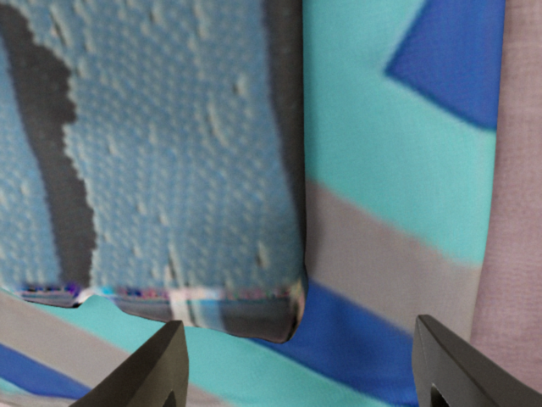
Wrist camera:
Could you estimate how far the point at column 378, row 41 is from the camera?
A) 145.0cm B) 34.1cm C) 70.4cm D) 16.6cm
D)
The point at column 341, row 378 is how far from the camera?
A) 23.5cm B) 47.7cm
A)
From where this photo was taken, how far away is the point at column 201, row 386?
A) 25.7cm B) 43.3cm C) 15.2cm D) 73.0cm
A)
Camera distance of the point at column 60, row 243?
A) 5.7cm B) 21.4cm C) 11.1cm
B)
